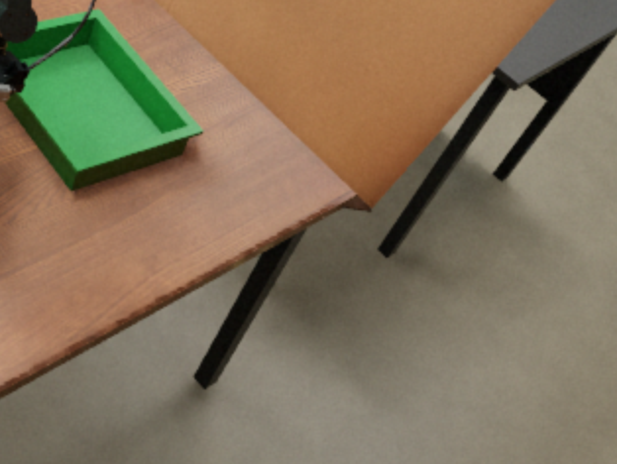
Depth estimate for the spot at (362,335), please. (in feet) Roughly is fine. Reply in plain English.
The spot at (362,335) sits about 9 feet away.

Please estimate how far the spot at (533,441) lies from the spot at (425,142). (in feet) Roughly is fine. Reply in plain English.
I get 4 feet.

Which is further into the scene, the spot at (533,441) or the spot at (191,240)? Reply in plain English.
The spot at (533,441).

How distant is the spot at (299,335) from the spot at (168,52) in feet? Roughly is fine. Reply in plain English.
It comes to 3 feet.

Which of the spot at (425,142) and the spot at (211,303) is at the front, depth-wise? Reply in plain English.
The spot at (425,142) is nearer.

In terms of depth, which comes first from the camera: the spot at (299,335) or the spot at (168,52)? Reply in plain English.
Pretty sure it's the spot at (168,52).

